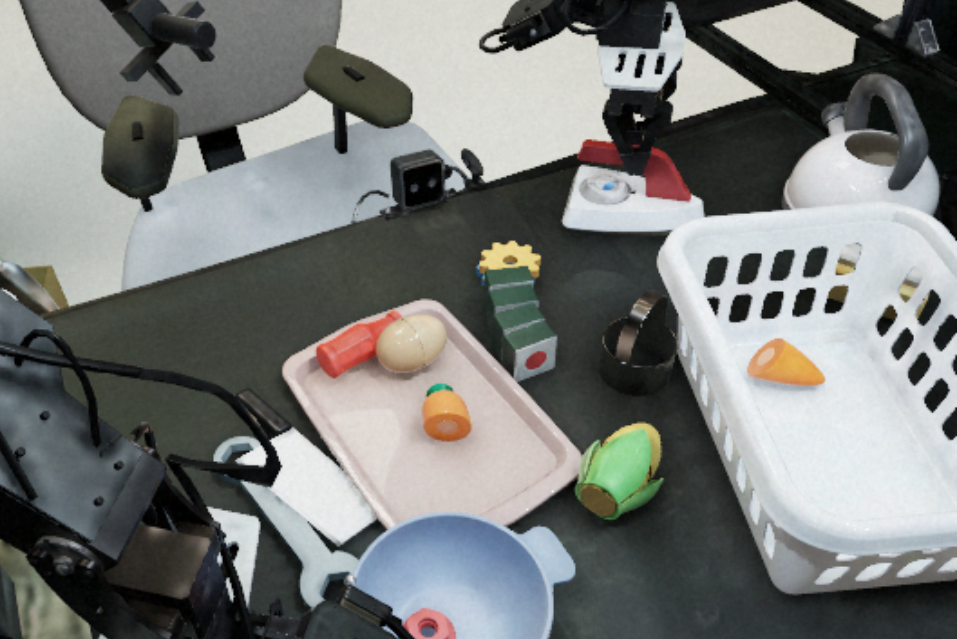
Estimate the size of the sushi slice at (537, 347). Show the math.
Actual span ≈ 4.5 cm
Edge pixels: (503, 360), (557, 341)
Span in pixels = √((557 − 503)² + (360 − 341)²) = 57 px
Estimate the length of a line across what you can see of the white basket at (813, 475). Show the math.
Actual span ≈ 26.7 cm
Edge pixels: (802, 208), (837, 589)
Span in pixels = √((837 − 802)² + (589 − 208)²) = 383 px
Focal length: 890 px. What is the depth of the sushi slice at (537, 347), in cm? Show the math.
Distance = focal length × actual span ÷ span in pixels = 890 × 4.5 ÷ 57 = 70.3 cm
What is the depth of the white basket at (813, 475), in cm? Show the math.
Distance = focal length × actual span ÷ span in pixels = 890 × 26.7 ÷ 383 = 62.0 cm
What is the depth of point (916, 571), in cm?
56.5
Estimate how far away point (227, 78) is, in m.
1.35
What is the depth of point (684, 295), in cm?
59.8
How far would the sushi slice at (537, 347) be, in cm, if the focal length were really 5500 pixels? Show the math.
Distance = focal length × actual span ÷ span in pixels = 5500 × 4.5 ÷ 57 = 434.2 cm
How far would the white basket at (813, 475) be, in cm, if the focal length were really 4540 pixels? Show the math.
Distance = focal length × actual span ÷ span in pixels = 4540 × 26.7 ÷ 383 = 316.5 cm
